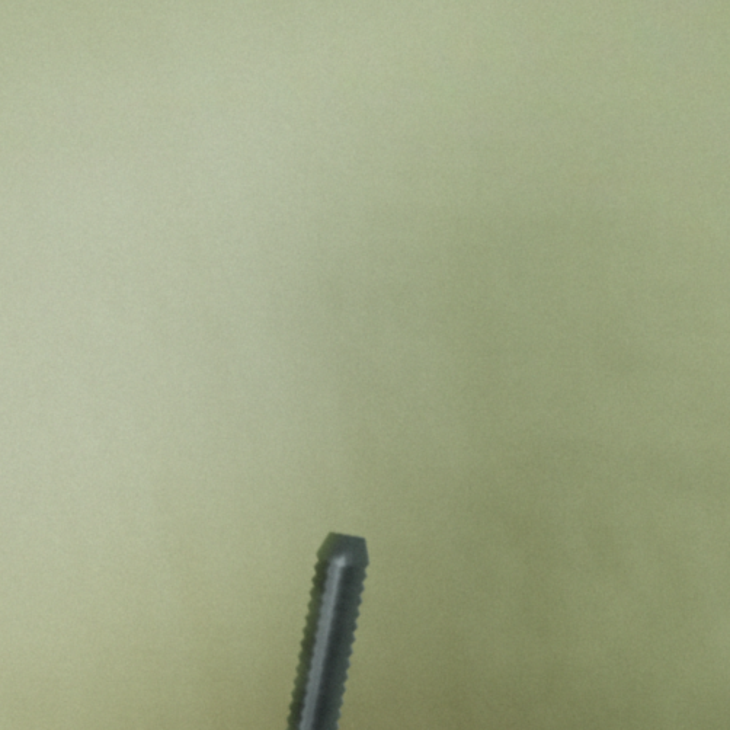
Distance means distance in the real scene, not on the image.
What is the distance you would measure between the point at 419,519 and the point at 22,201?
8.4 centimetres

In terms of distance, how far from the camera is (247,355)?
0.659ft

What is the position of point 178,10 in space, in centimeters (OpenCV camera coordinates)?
(-3.1, -5.8, 20.4)

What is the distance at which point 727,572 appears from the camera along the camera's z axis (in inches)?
8.11

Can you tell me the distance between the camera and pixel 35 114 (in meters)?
0.20

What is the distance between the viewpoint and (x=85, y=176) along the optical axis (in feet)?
0.66

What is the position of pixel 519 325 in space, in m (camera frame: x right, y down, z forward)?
(0.025, -0.006, 0.206)

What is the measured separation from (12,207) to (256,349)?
4.6cm

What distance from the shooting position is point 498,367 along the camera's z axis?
20.5cm

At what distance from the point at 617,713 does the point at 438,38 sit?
0.379ft

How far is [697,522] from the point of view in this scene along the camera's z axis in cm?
20.6

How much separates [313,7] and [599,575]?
0.344 feet

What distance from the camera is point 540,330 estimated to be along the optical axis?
0.21m

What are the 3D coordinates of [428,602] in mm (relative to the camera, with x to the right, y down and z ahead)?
(10, 39, 201)

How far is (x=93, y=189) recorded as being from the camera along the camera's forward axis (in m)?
0.20

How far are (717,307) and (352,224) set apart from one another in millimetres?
62

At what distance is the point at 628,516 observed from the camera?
20.5 centimetres

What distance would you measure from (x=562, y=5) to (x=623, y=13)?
0.01m
